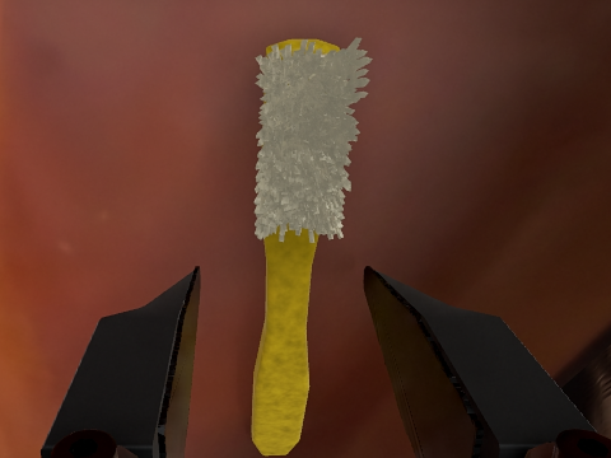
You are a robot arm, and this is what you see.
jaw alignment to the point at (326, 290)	right 1 cm, down 1 cm
